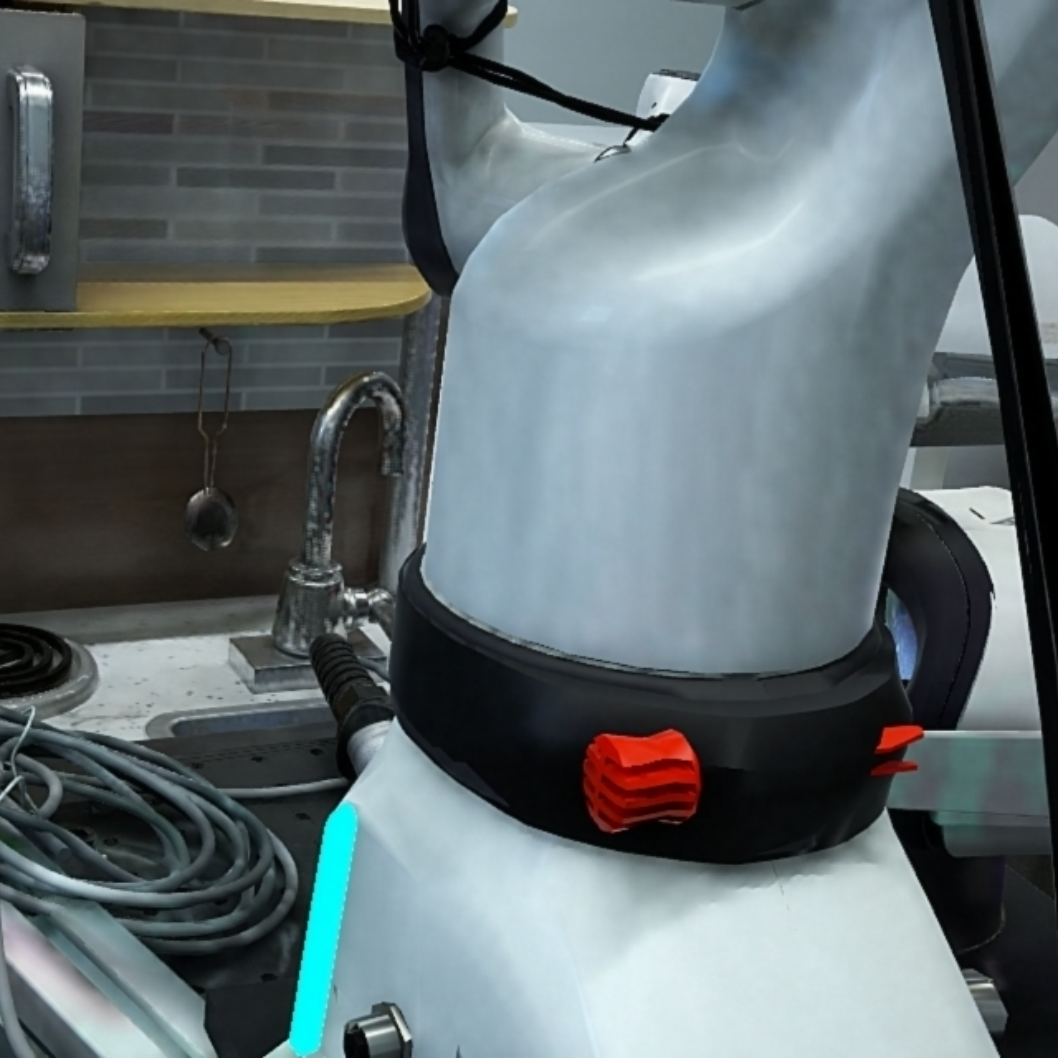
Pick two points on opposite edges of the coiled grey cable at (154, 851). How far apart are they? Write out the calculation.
Physical size ≈ 9.6 cm
Edge pixels: (40, 809), (293, 902)
Apparent size = √((293 - 40)² + (902 - 809)²) = 270 px
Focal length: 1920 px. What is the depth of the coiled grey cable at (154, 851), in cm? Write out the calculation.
Depth = focal length · physical size / apparent size = 1920 · 9.6 / 270 = 68.3 cm
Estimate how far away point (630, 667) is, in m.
0.423
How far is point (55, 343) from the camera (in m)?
1.216
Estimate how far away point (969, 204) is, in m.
0.341
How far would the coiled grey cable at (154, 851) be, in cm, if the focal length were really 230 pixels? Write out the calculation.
Depth = focal length · physical size / apparent size = 230 · 9.6 / 270 = 8.2 cm
